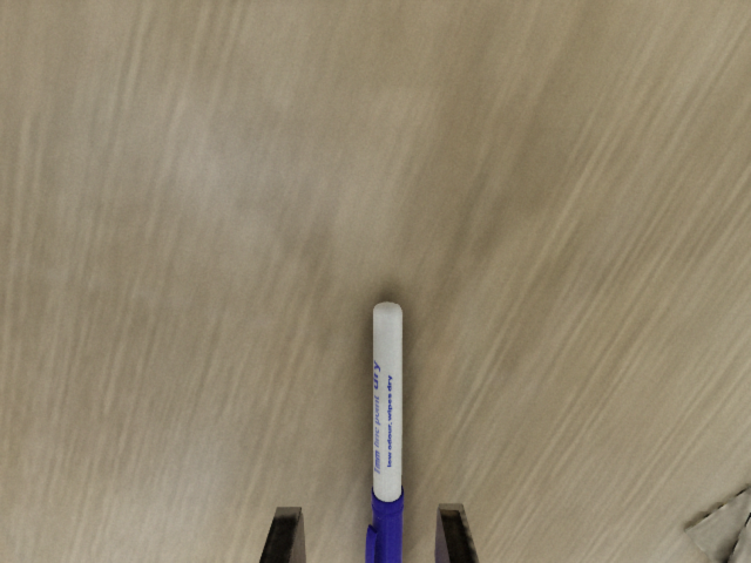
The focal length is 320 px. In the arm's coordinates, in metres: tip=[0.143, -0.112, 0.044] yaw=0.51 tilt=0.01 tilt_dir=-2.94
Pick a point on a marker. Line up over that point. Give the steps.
Marker: at (390, 490)
Spot straight below the gripper: (373, 447)
Gap right in the image ≈ 0.006 m
Gap up in the image ≈ -0.015 m
Image right, in the arm's axes = (cos(yaw), sin(yaw)) = (cos(0.51), sin(0.51)) = (0.873, 0.488)
Image up, in the arm's axes = (-sin(yaw), cos(yaw)) = (-0.488, 0.873)
Move = gap right × image right + gap up × image up = 0.006 × (0.873, 0.488) + (-0.015) × (-0.488, 0.873) = (0.013, -0.010) m
Target = tip + move = (0.143, -0.112) + (0.013, -0.010) = (0.156, -0.122) m
Distance to move = √(0.013² + (-0.010)²) = 0.016 m
Already lined up (within 0.02 m)? 0.016 < 0.02, so yes
